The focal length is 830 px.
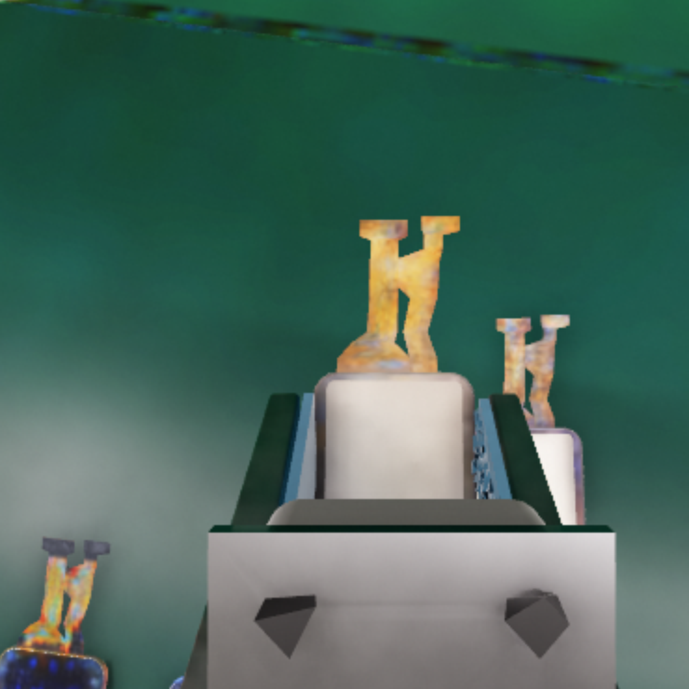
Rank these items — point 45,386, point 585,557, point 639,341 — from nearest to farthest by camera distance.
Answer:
point 585,557
point 639,341
point 45,386

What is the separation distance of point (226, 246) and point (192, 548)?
9.6 centimetres

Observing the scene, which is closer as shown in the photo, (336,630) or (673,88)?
(336,630)

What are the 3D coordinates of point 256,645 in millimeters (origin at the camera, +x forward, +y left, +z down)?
(57, 6, 20)

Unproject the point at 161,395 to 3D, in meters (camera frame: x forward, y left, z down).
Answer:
(0.272, 0.059, 0.016)

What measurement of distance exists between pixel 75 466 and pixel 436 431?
0.474 feet

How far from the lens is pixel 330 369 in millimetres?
265

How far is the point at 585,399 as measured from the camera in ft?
0.824

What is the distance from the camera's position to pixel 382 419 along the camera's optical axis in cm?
17.6

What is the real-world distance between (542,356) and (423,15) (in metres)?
0.123

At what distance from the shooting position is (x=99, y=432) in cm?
27.3

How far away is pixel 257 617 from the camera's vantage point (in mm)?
55

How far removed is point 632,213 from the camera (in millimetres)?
257

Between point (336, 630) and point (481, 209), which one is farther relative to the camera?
point (481, 209)

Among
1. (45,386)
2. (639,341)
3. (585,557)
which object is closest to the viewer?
(585,557)

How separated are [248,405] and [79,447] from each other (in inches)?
2.23

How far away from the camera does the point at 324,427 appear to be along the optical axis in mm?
177

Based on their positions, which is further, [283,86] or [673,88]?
[283,86]

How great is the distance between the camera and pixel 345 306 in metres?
0.267

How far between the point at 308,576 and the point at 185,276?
0.752 ft

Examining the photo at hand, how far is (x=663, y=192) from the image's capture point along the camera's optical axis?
10.11 inches

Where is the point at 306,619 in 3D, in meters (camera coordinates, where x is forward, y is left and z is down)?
(0.054, 0.002, 0.017)

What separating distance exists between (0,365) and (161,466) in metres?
0.065
